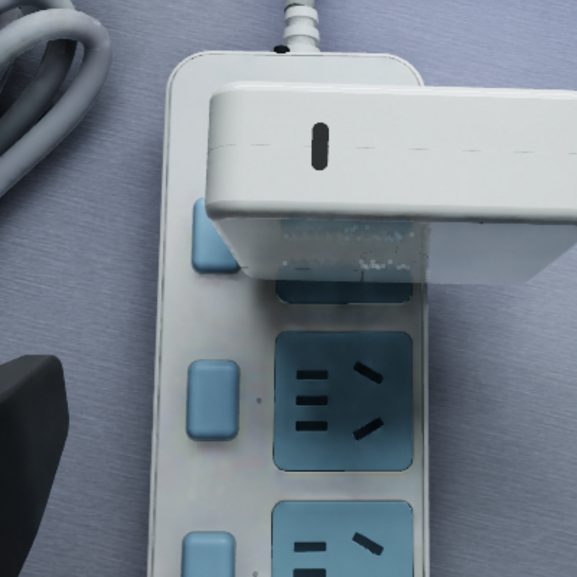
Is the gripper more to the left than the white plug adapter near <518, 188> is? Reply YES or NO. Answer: YES.
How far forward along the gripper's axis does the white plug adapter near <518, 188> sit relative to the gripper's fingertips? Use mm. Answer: 57 mm.
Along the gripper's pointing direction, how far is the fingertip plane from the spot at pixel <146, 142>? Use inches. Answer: 6.6 in.
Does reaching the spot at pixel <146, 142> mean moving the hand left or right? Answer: Left.
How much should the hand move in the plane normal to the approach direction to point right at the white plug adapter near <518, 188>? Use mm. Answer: Right 21 mm, up 11 mm.
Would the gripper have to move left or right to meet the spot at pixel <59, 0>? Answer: Left.
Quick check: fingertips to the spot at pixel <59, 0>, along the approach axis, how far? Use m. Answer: 0.160 m.
